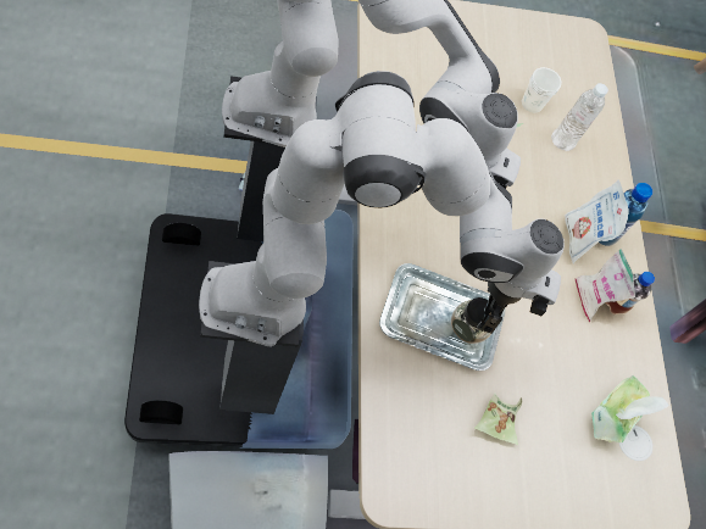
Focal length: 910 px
The photo places the clear bottle at (x=579, y=122) at a depth of 217 centimeters.
Going straight from the small green snack bag at (x=490, y=422) to the clear bottle at (x=579, y=122) covers 77 centimeters.
From the camera, the spot at pixel (x=381, y=261) is more distant than the spot at pixel (x=454, y=181) by 65 centimeters.
From where the picture was taken, the small green snack bag at (x=490, y=422) is about 189 centimeters away.
The depth of the spot at pixel (x=593, y=363) is 202 centimeters.
